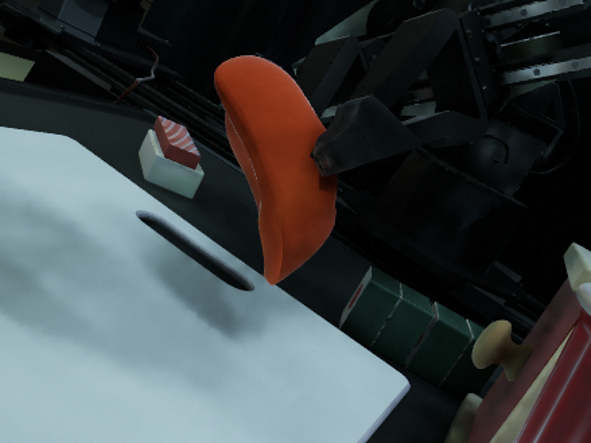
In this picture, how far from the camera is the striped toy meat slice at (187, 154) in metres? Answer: 0.442 m.
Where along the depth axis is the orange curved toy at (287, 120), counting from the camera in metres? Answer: 0.225 m.
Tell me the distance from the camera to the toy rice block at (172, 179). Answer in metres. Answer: 0.447 m.
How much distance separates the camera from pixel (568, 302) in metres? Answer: 0.261 m.
